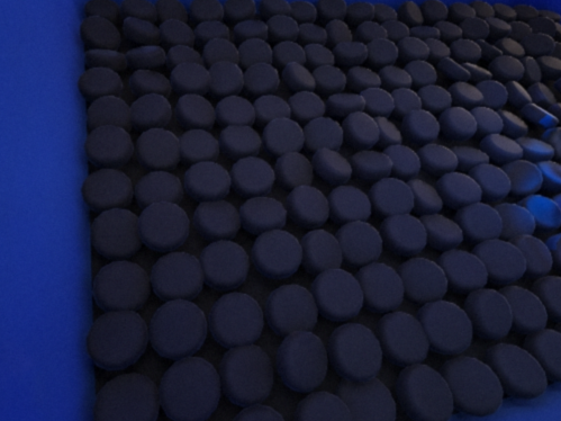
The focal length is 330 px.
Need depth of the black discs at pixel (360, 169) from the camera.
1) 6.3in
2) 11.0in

2)

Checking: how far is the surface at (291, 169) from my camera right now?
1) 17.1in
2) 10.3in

2)

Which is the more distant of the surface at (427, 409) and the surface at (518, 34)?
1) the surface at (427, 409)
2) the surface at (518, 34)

2)

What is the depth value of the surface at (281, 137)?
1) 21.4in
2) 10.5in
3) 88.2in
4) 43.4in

2)

